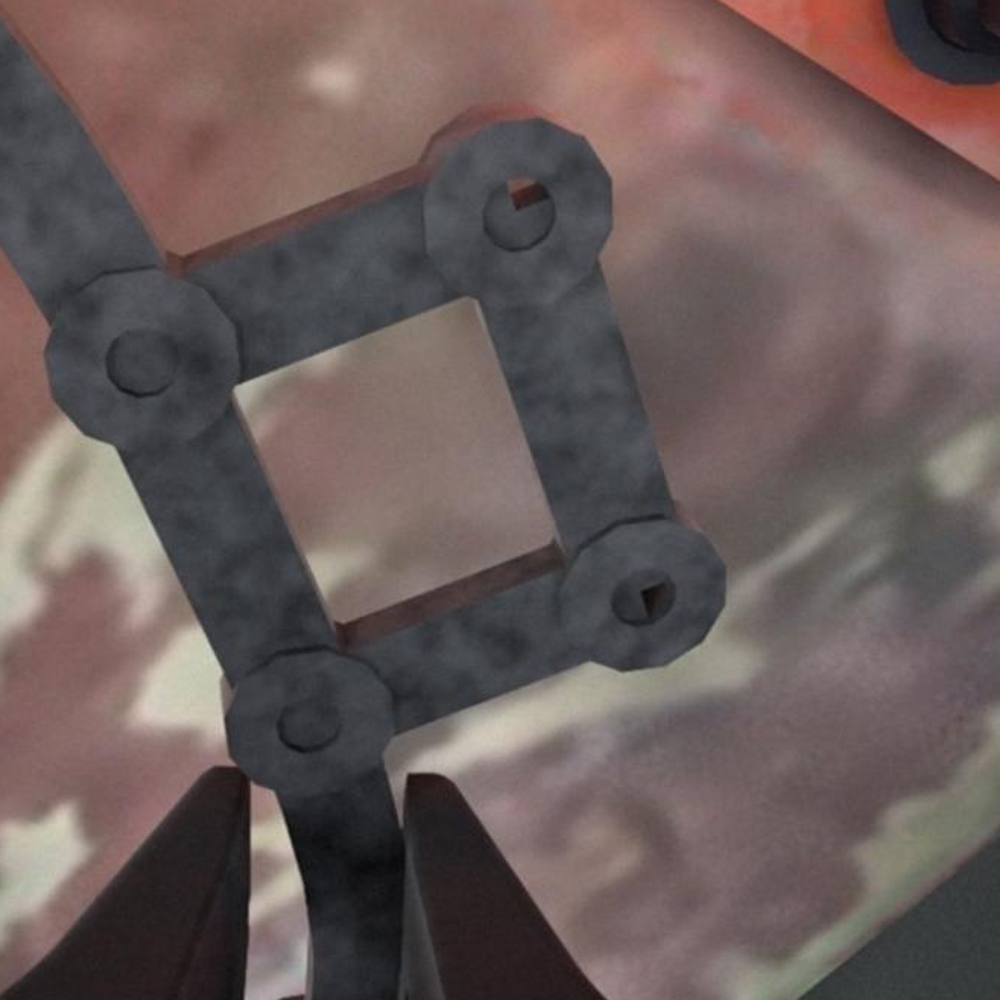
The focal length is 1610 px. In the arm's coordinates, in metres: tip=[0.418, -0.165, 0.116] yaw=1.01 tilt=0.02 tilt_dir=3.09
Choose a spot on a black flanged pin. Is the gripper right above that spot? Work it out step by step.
Black flanged pin: at (943, 12)
Where the gripper would land: (347, 513)
Gap right in the image ~ 0.041 m
Gap up in the image ~ 0.055 m
Image right, in the arm's axes = (cos(yaw), sin(yaw)) = (cos(1.01), sin(1.01)) = (0.532, 0.847)
Image up, in the arm's axes = (-sin(yaw), cos(yaw)) = (-0.847, 0.532)
Move = gap right * image right + gap up * image up = 0.041 * (0.532, 0.847) + 0.055 * (-0.847, 0.532) = (-0.025, 0.064) m
Target = tip + move = (0.418, -0.165) + (-0.025, 0.064) = (0.393, -0.101) m
Distance to move = sqrt((-0.025)**2 + 0.064**2) = 0.069 m
Lined up (within 0.02 m)? 0.069 >= 0.02, so no
